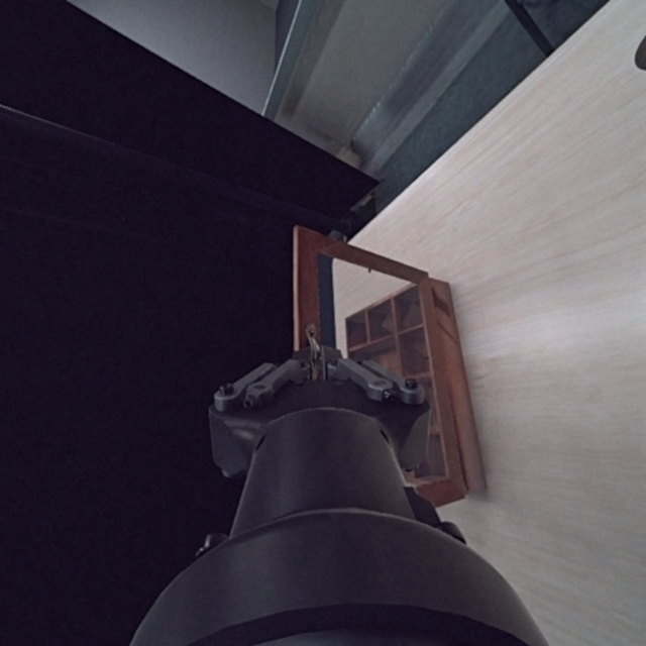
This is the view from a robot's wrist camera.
Next: the surface at (x=420, y=504) or the surface at (x=217, y=453), which is closer to the camera? Tell me briefly.
The surface at (x=420, y=504), I think.
Give me the range from the camera to the surface at (x=405, y=584). Report lengths in centimeters. Roughly is fine. Tell me briefly.
The camera is 3 centimeters from the surface at (x=405, y=584).
The surface at (x=379, y=436) — depth in centimeters? Roughly is fine. Tell me briefly.
The depth is 9 centimeters.
how far apart the surface at (x=325, y=434) and the surface at (x=379, y=436)
Report lengths in centimeters. Roughly is fine. Tell me briefly.
Estimated: 2 centimeters.
What is the distance between the camera and the surface at (x=312, y=426) in centimeters? Roughly is fine. Tell me briefly.
Approximately 8 centimeters.
The surface at (x=314, y=262) or the surface at (x=325, y=434): which one is farther away from the camera? Tell me briefly.
I think the surface at (x=314, y=262).
Judging from the image, how far is the surface at (x=217, y=453) from the surface at (x=314, y=262) in centimeters? Roughly is fine. Tell me briefly.
It comes to 19 centimeters.
